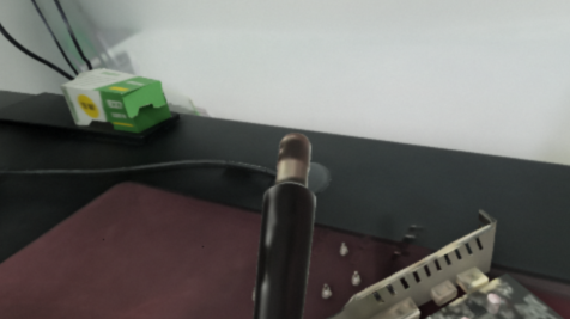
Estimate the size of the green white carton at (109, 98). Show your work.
Physical span: about 13.5 cm
Edges: (62, 92), (168, 106)
Span in the image = sqrt((168 - 62)^2 + (106 - 92)^2) = 107 px
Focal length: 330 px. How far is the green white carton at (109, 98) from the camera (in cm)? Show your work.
Distance = focal length * physical span / span in the image = 330 * 13.5 / 107 = 41.6 cm
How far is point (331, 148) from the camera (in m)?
0.376
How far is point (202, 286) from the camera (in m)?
0.219
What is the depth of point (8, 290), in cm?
22.3
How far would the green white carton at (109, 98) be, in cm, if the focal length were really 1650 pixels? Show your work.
Distance = focal length * physical span / span in the image = 1650 * 13.5 / 107 = 208.2 cm
